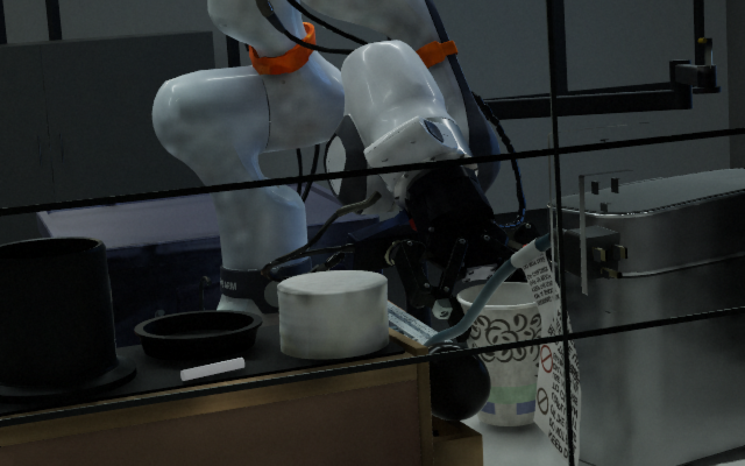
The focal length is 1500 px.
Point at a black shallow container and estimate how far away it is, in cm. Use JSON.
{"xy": [197, 340], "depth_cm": 84.0}
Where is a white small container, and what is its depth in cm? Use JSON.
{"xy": [343, 301], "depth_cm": 82.6}
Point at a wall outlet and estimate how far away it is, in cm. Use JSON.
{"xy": [583, 248], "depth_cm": 83.2}
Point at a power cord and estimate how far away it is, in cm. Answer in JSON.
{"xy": [517, 259], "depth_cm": 94.6}
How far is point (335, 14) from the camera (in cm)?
158.5
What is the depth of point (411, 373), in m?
0.834
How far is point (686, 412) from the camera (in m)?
1.205
